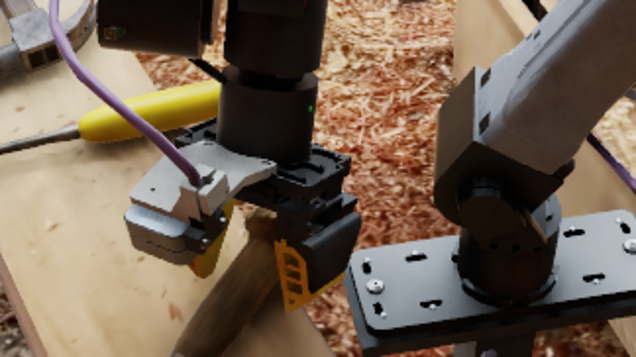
Q1. Which would the camera see as farther away: point <605, 208> or point <395, 138>?
A1. Point <395, 138>.

Q2. Which would the camera see as farther away: point <617, 128> or point <501, 101>?
A2. Point <617, 128>.

Q3. Work out how far point <479, 342> is from point <605, 208>. In cm, please.
A3. 18 cm.

Q4. Compute the depth of point <108, 263> in camera coordinates. In cm, please.
A4. 82 cm.

Q5. the depth at point <479, 342>? In cm, please.
A5. 86 cm.

Q6. What's the depth to point <519, 238>? In cm, please.
A6. 76 cm.

Q7. Next, the distance between point <617, 128> and point <501, 101>. In cm, please.
A7. 27 cm.

Q8. Estimate, in the real 3D scene, the distance from point <108, 263> to point <395, 138>. In cm, please.
A8. 48 cm.

